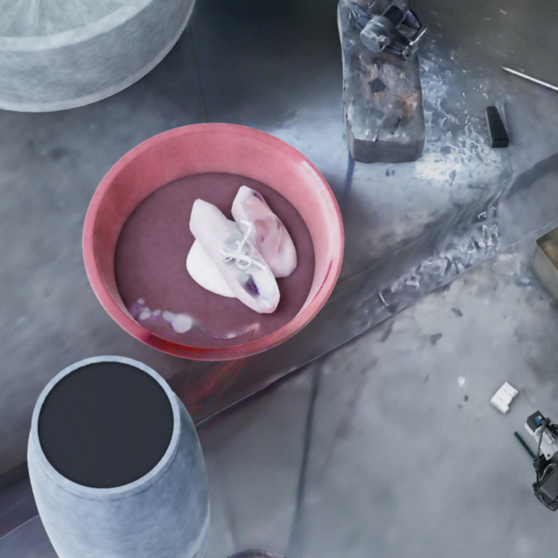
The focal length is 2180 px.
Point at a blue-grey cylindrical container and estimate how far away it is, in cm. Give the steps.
Pixel: (121, 474)
Edge pixels: (27, 456), (203, 456)
Apparent span = 203 − 27 = 176 px
Physical span ≈ 31.9 cm
Depth = focal length × physical span / apparent span = 2180 × 31.9 / 176 = 395.1 cm
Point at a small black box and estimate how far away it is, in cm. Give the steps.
Pixel: (497, 125)
Edge pixels: (493, 105), (501, 147)
Apparent span = √((501 − 493)² + (147 − 105)²) = 43 px
Physical span ≈ 9.3 cm
Depth = focal length × physical span / apparent span = 2180 × 9.3 / 43 = 471.5 cm
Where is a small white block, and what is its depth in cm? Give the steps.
Pixel: (505, 393)
Edge pixels: (496, 408), (513, 387)
Apparent span = √((513 − 496)² + (408 − 387)²) = 27 px
Physical span ≈ 5.5 cm
Depth = focal length × physical span / apparent span = 2180 × 5.5 / 27 = 444.1 cm
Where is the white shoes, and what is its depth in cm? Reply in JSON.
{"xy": [268, 244], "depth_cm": 453.9}
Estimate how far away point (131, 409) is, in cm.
381.7
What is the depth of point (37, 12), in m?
4.847
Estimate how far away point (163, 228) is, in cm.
459.6
